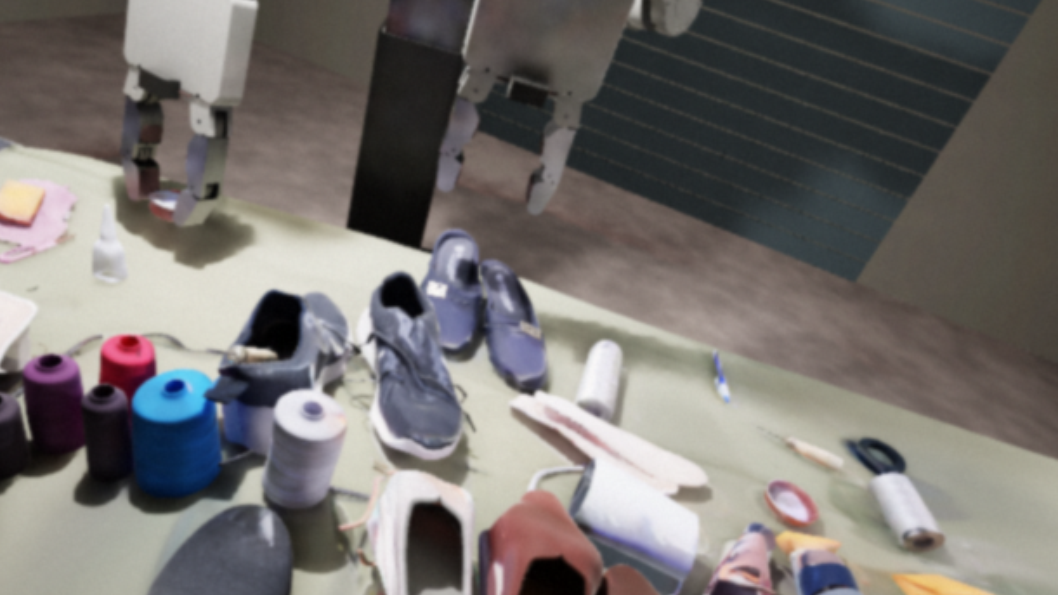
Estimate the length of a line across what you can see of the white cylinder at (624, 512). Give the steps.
Physical size ≈ 14.1 cm
Edges: (575, 488), (697, 549)
Apparent size = √((697 - 575)² + (549 - 488)²) = 136 px
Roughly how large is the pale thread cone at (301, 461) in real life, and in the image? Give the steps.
Physical size ≈ 10.7 cm
Edges: (293, 508), (315, 392)
Apparent size = √((315 - 293)² + (508 - 392)²) = 118 px
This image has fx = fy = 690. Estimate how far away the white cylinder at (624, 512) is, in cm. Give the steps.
Distance from the camera = focal length · physical size / apparent size = 690 · 14.1 / 136 = 71.5 cm
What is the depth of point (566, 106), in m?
0.780
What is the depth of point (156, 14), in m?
0.785
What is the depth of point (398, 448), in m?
0.680
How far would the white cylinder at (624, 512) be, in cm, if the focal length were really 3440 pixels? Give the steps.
Distance from the camera = focal length · physical size / apparent size = 3440 · 14.1 / 136 = 356.6 cm
